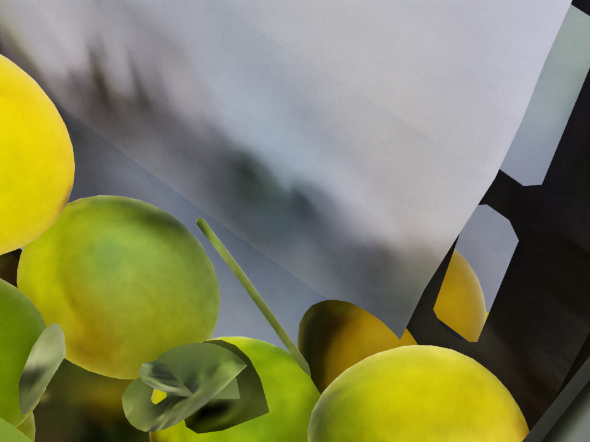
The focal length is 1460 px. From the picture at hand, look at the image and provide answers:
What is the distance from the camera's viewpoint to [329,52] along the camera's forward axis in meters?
0.314

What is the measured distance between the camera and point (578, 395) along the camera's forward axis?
179 mm

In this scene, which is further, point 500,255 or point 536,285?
point 500,255

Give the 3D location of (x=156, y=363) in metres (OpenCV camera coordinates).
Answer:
(-0.036, 0.037, 0.381)

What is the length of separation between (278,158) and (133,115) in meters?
0.050

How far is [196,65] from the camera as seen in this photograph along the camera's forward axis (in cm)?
35.2

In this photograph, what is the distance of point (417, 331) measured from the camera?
0.367 m

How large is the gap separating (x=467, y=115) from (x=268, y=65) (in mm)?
55

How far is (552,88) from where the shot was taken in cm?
35.2

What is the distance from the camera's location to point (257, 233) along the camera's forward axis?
0.381 meters

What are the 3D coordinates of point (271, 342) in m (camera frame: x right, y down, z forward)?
(-0.007, 0.034, 0.408)

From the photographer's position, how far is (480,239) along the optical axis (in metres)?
0.399

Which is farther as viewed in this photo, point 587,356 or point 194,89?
point 194,89

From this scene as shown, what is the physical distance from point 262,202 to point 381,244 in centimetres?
3.7

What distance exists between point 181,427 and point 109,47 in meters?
0.099

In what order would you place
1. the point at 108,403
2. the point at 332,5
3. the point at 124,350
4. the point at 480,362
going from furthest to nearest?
the point at 108,403, the point at 124,350, the point at 480,362, the point at 332,5

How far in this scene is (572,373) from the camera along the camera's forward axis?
33.4cm

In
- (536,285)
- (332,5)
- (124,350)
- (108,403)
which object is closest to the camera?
(332,5)

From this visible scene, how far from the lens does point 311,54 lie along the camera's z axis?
31.8 centimetres

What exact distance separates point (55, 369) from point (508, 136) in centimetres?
12.3

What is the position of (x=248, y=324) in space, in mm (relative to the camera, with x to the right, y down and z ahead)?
(-13, 29, 410)

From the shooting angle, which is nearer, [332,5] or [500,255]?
[332,5]

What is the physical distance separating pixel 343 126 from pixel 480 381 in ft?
0.217
